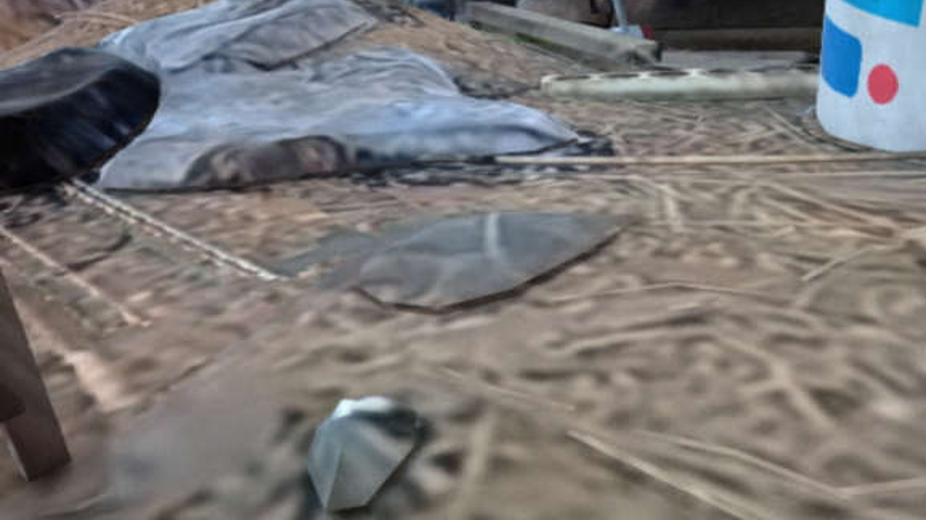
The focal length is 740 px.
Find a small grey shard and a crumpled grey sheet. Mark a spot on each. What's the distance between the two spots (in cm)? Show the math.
Small grey shard: pixel (361, 435), depth ≈ 18.1 cm
Crumpled grey sheet: pixel (257, 28), depth ≈ 64.4 cm
Gap across the image ≈ 27.6 cm
Depth gap = 64.4 − 18.1 = 46.3 cm
Total distance = √(gap across the image² + depth gap²) = √(27.6² + 46.3²) = 53.9 cm
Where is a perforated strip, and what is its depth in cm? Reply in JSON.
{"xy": [692, 79], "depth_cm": 67.9}
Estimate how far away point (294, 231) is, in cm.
36.8
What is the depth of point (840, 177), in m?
0.425
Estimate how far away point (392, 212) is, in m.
0.392
